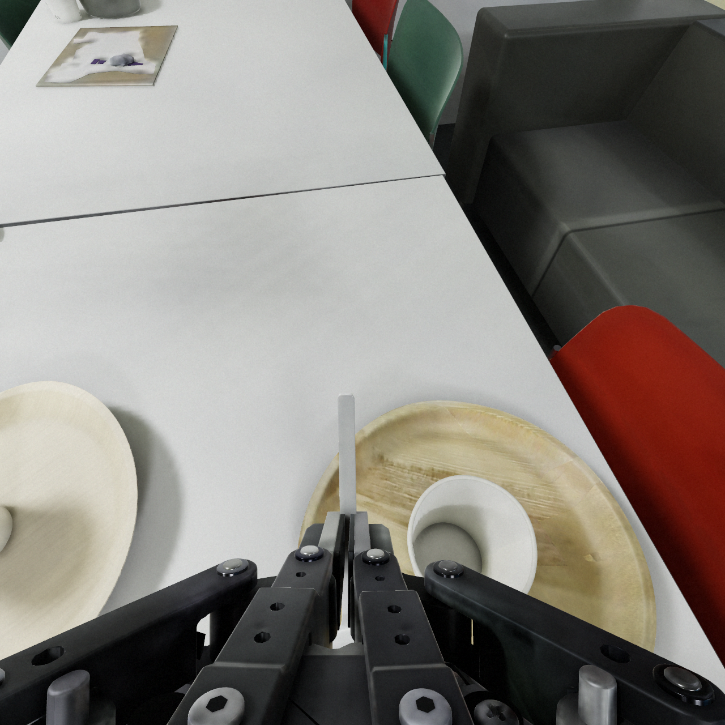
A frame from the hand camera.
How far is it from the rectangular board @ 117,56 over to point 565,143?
The actual distance between the rectangular board @ 117,56 and point 565,143 is close to 129 cm.

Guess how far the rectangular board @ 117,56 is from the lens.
From where the picture was taken, the rectangular board @ 117,56 is about 80 cm away.

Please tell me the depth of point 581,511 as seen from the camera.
The image puts point 581,511 at a depth of 33 cm.

